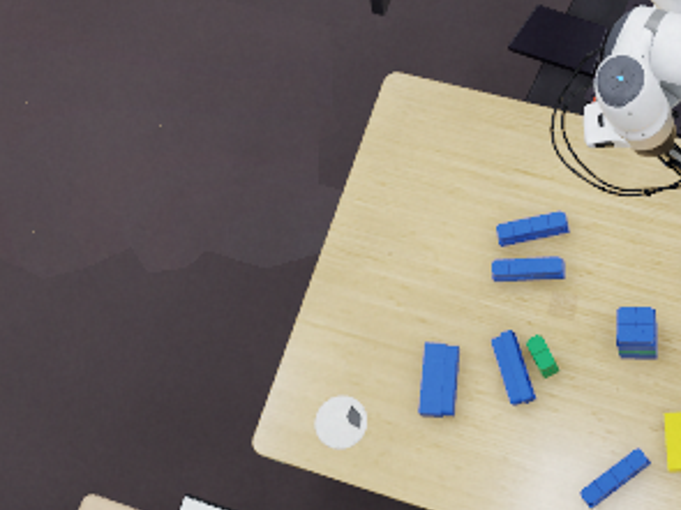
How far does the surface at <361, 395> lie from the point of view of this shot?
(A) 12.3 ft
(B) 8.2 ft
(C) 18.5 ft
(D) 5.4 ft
(B) 8.2 ft
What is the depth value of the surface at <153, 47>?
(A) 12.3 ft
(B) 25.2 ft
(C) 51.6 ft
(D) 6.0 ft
(A) 12.3 ft
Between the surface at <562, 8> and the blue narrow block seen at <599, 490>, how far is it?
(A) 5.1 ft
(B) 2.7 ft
(A) 5.1 ft
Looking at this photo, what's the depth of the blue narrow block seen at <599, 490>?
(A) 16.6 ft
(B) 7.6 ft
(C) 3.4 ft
(B) 7.6 ft
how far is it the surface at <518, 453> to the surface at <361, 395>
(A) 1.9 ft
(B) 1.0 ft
(B) 1.0 ft
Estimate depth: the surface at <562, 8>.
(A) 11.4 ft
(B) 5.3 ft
(A) 11.4 ft
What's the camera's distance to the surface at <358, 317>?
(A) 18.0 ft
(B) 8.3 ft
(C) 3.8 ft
(B) 8.3 ft
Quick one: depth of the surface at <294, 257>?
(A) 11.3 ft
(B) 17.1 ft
(A) 11.3 ft
